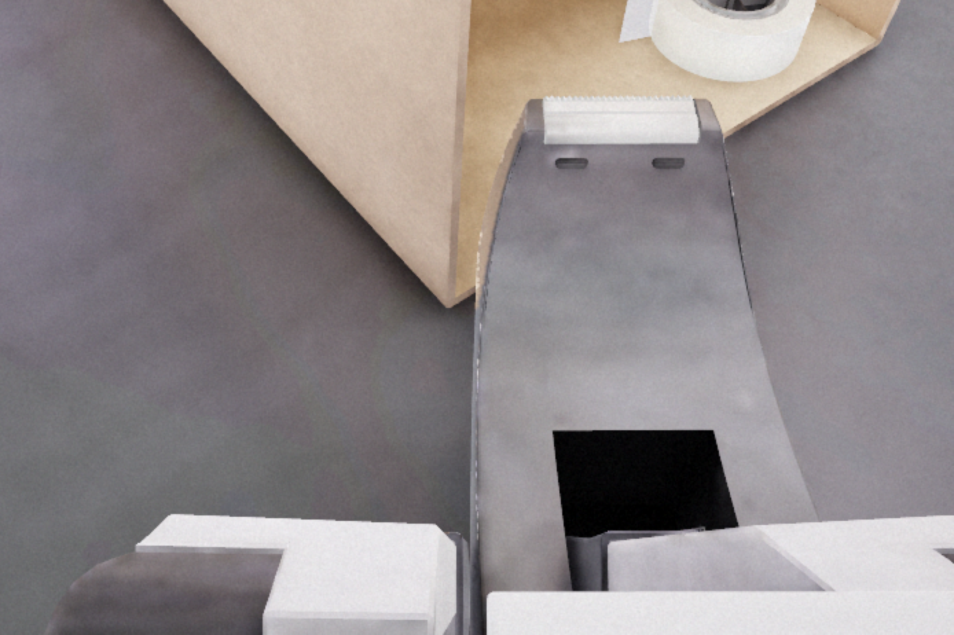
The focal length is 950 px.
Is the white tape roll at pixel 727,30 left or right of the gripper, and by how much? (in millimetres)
About 80 mm right.
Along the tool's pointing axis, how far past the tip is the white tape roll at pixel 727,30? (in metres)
Approximately 0.146 m.
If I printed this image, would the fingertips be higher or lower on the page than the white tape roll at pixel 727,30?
The fingertips are lower in the image.
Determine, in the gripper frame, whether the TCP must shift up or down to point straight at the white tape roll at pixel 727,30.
Shift up.
